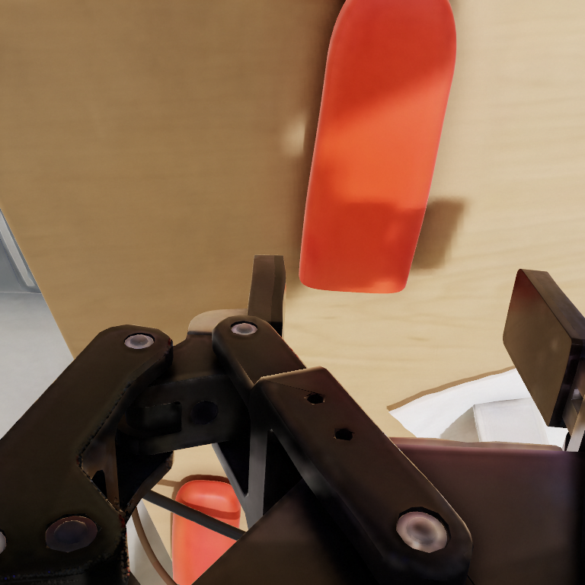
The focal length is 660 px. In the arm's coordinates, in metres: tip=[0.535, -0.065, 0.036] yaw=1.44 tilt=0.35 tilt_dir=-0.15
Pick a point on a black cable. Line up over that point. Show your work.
Black cable: pixel (180, 511)
Spot straight below the gripper: (380, 178)
Gap right in the image ≈ -0.077 m
Gap up in the image ≈ -0.229 m
Image right, in the arm's axes = (cos(yaw), sin(yaw)) = (cos(1.44), sin(1.44)) = (0.130, 0.991)
Image up, in the arm's axes = (-sin(yaw), cos(yaw)) = (-0.991, 0.130)
Move = gap right × image right + gap up × image up = -0.077 × (0.130, 0.991) + (-0.229) × (-0.991, 0.130) = (0.217, -0.106) m
Target = tip + move = (0.535, -0.065) + (0.217, -0.106) = (0.752, -0.171) m
Length of the move = √(0.217² + (-0.106)²) = 0.242 m
Lined up to begin with (within 0.02 m)? 0.242 ≥ 0.02, so no
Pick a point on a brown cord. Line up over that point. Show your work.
Brown cord: pixel (137, 525)
Spot straight below the gripper: (380, 178)
Gap right in the image ≈ -0.132 m
Gap up in the image ≈ -0.398 m
Image right, in the arm's axes = (cos(yaw), sin(yaw)) = (cos(1.44), sin(1.44)) = (0.130, 0.991)
Image up, in the arm's axes = (-sin(yaw), cos(yaw)) = (-0.991, 0.130)
Move = gap right × image right + gap up × image up = -0.132 × (0.130, 0.991) + (-0.398) × (-0.991, 0.130) = (0.377, -0.183) m
Target = tip + move = (0.535, -0.065) + (0.377, -0.183) = (0.912, -0.248) m
Length of the move = √(0.377² + (-0.183)²) = 0.419 m
Lined up to begin with (within 0.02 m)? 0.419 ≥ 0.02, so no
